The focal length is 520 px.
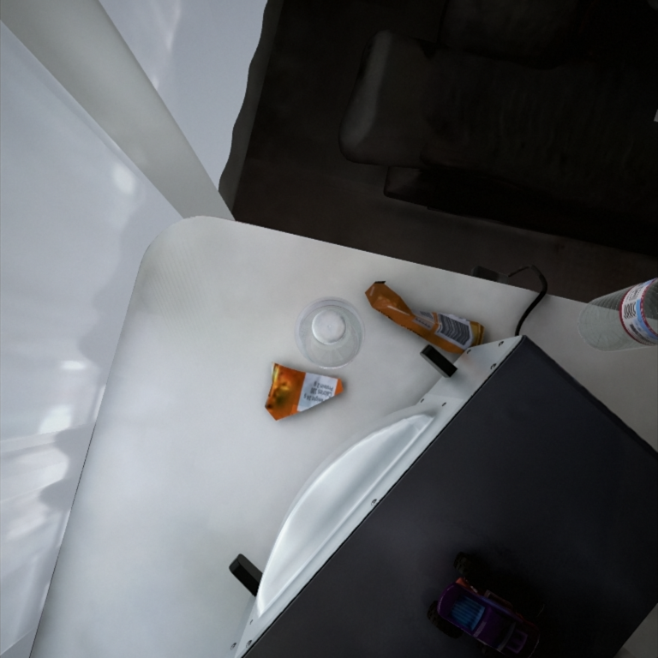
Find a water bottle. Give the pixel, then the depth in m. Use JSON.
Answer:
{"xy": [626, 318], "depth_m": 0.498}

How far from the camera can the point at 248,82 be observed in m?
1.281

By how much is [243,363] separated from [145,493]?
186 mm

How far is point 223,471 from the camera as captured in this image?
1.947 feet

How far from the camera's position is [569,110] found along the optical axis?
97.0cm

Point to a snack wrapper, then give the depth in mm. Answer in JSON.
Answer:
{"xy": [315, 390], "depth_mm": 594}

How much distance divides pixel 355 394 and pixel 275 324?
0.126 metres

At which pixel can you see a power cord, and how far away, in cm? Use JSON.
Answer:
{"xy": [538, 299], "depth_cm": 59.8}

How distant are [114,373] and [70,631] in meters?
0.289

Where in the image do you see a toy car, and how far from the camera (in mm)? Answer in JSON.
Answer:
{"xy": [503, 634], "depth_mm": 332}

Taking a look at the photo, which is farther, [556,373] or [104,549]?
[104,549]

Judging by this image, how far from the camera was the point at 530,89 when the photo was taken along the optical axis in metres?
0.971

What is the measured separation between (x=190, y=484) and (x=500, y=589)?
355mm

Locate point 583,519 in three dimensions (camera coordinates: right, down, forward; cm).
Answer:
(19.0, 14.3, 38.7)

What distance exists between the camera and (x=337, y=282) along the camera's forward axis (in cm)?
61.5

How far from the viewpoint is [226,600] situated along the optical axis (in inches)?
22.80

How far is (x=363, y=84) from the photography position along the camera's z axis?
0.996 meters

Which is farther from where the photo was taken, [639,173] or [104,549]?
[639,173]

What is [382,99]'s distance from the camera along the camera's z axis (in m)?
0.977

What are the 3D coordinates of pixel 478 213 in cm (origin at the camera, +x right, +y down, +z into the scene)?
(37.5, -28.9, 129.5)

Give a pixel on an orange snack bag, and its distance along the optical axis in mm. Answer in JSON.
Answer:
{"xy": [428, 325], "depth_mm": 589}

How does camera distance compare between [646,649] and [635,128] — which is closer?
[646,649]
